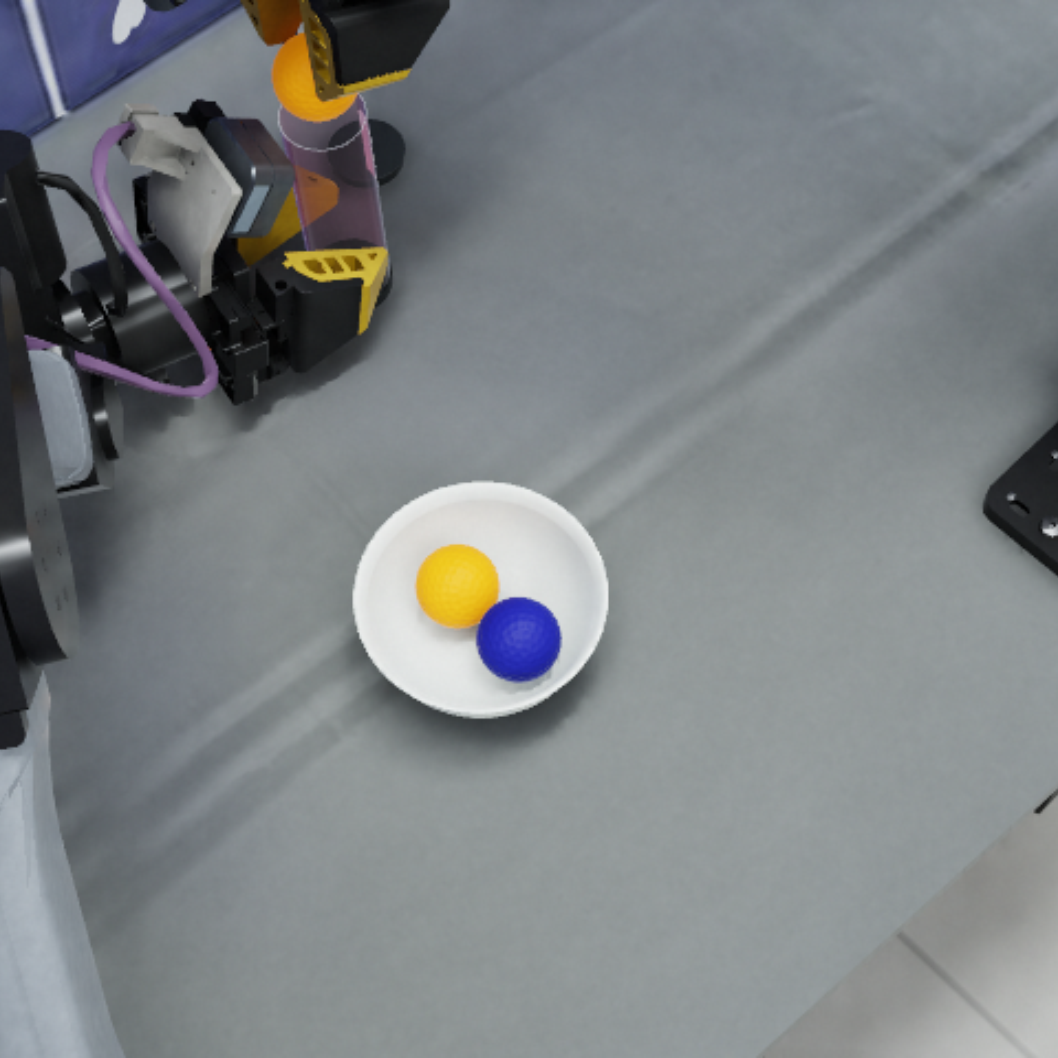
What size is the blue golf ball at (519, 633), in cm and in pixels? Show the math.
Actual span ≈ 3.8 cm
Endpoints: (519, 597), (519, 682)
Apparent span = 682 - 597 = 85 px
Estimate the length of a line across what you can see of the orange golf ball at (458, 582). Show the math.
Actual span ≈ 3.8 cm
Endpoints: (427, 614), (486, 555)
Apparent span = √((486 - 427)² + (614 - 555)²) = 83 px
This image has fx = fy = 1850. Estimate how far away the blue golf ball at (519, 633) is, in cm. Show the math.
Depth = focal length × actual span / apparent span = 1850 × 3.8 / 85 = 82.7 cm
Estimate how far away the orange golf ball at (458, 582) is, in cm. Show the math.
Depth = focal length × actual span / apparent span = 1850 × 3.8 / 83 = 84.7 cm
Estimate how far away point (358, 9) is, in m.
0.735
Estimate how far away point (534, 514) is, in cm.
84.6
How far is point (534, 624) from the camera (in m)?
0.818
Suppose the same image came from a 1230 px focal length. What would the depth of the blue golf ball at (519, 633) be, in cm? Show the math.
Depth = focal length × actual span / apparent span = 1230 × 3.8 / 85 = 55.0 cm
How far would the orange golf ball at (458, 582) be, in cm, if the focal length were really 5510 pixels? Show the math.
Depth = focal length × actual span / apparent span = 5510 × 3.8 / 83 = 252.3 cm
